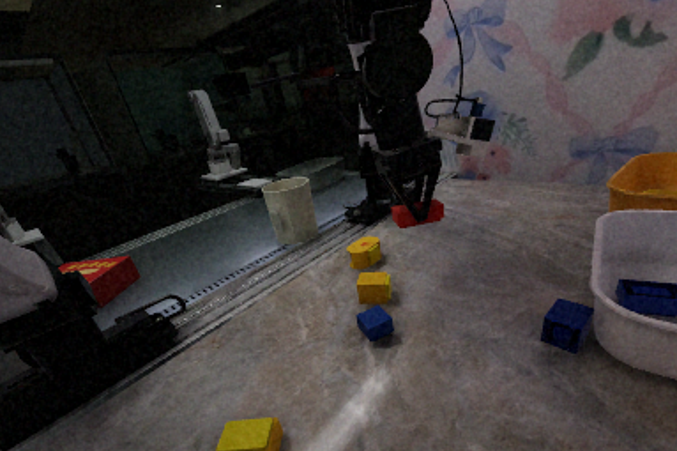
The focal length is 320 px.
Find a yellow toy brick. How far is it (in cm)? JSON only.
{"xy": [243, 439], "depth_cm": 26.2}
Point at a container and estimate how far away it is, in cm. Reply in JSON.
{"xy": [289, 213], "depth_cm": 62.7}
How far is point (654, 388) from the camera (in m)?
0.27
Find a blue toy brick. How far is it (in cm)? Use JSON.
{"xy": [570, 326], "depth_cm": 30.1}
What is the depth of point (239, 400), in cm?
32.9
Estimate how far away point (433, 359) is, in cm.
33.3
